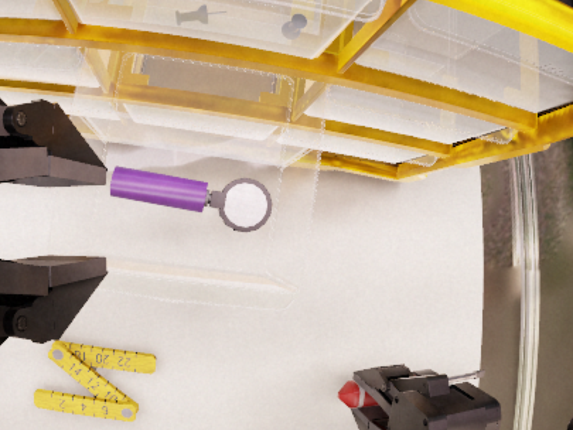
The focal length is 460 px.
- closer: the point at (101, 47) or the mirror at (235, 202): The point at (101, 47).
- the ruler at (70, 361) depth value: 0.361 m.
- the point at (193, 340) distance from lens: 0.396 m.
